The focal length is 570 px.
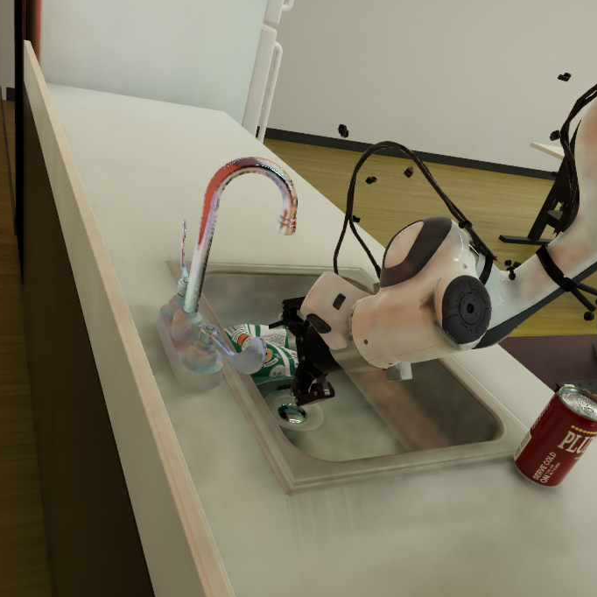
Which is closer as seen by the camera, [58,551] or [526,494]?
[526,494]

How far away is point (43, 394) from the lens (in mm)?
1290

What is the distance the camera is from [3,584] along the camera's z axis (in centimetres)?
120.6

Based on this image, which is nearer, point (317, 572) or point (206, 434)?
point (317, 572)

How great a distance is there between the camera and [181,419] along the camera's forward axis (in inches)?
22.68

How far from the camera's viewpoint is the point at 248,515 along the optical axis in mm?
489

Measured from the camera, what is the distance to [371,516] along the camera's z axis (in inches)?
20.72

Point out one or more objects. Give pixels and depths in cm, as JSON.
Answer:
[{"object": "red soda can", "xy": [556, 438], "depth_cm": 60.3}, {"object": "faucet handle", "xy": [255, 347], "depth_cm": 55.1}, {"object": "faucet spout", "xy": [207, 219], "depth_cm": 60.3}]

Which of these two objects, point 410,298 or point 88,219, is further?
point 88,219

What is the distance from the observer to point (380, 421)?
2.811ft

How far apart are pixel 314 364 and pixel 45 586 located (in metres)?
0.96

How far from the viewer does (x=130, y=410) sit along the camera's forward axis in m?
0.47

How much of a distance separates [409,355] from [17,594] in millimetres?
1117

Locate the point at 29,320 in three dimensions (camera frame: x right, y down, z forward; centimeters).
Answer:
(-82.7, 7.0, 171.8)

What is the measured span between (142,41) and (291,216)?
1.42 m

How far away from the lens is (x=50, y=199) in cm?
104.3

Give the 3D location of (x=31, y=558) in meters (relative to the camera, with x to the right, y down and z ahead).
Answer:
(-0.632, 0.617, 1.278)

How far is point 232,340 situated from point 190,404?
28.6 cm
